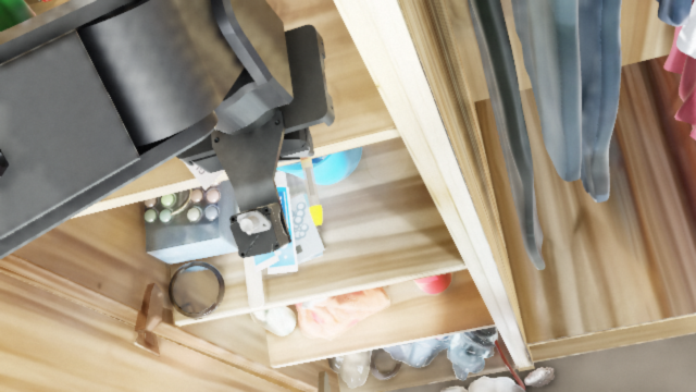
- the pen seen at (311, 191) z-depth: 23.1 inches
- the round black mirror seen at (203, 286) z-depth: 40.8 inches
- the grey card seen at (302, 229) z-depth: 40.6 inches
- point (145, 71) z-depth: 14.2 inches
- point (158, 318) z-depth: 38.2 inches
